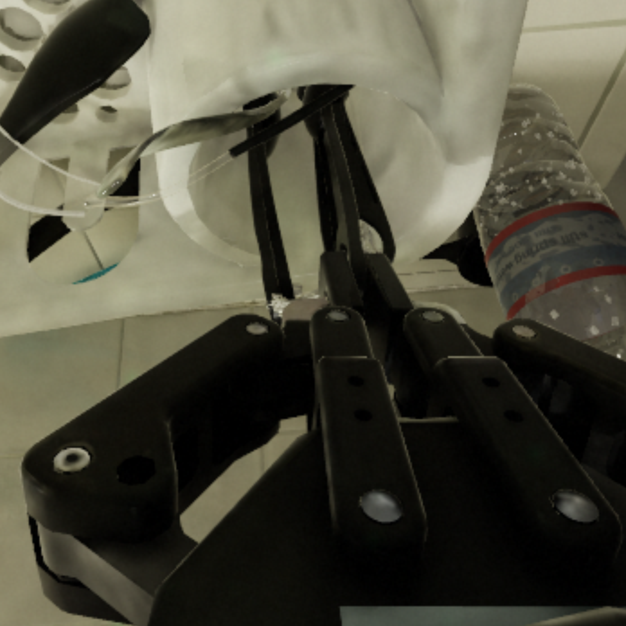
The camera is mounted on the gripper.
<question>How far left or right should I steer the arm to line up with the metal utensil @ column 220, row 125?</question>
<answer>Left 3.9 cm</answer>
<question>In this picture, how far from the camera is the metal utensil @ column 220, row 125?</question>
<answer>17.6 cm</answer>
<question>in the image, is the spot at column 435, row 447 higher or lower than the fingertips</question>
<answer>Lower</answer>
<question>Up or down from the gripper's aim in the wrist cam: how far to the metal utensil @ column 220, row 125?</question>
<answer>Up 4.3 cm</answer>
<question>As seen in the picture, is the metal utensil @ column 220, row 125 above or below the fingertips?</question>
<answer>Above</answer>
